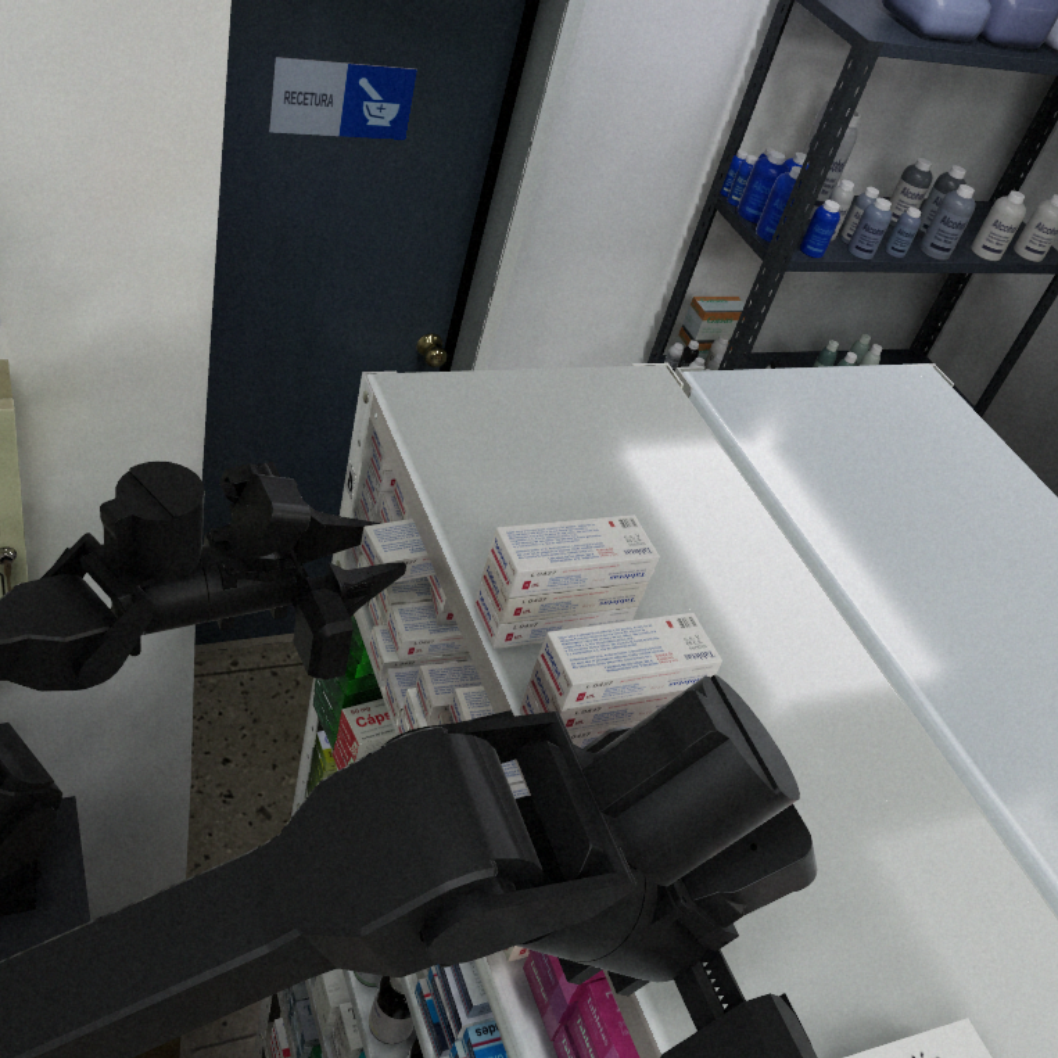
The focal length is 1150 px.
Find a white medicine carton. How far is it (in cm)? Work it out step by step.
Location: (541, 558)
Edges: (493, 563), (652, 546)
Apparent size = sqrt((652 - 493)^2 + (563 - 546)^2) = 160 px
True size: about 11.2 cm
Distance from the camera = focal length * true size / apparent size = 1150 * 11.2 / 160 = 80.5 cm
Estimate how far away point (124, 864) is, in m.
1.897
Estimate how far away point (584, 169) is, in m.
2.467
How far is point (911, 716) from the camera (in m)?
0.851
